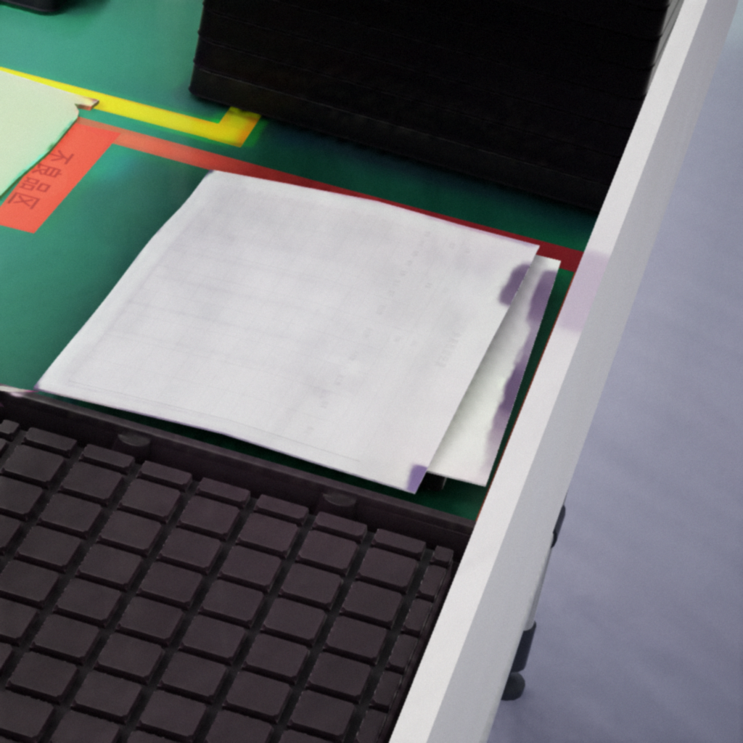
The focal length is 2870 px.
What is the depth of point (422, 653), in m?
1.390
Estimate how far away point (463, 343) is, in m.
1.607
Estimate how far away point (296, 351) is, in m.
1.568
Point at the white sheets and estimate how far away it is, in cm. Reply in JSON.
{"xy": [360, 334], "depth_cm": 159.6}
